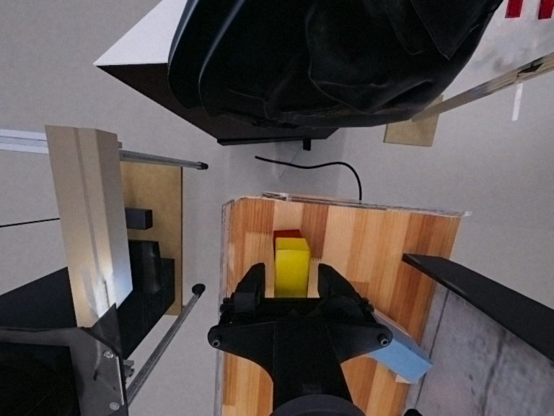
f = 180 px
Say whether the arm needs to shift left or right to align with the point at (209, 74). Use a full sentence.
With respect to the fingers, the point at (209, 74) is located on the left.

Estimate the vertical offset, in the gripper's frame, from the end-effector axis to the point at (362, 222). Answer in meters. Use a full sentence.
For the arm to point straight at the point at (362, 222), its up/down shift in the end effector's frame is 0.038 m up.

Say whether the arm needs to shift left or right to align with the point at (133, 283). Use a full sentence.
With respect to the fingers, the point at (133, 283) is located on the left.

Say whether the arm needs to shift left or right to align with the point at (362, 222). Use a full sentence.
With respect to the fingers, the point at (362, 222) is located on the right.

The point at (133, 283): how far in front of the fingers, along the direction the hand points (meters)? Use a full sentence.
For the fingertips to be even with the point at (133, 283), the arm must advance 0.043 m.

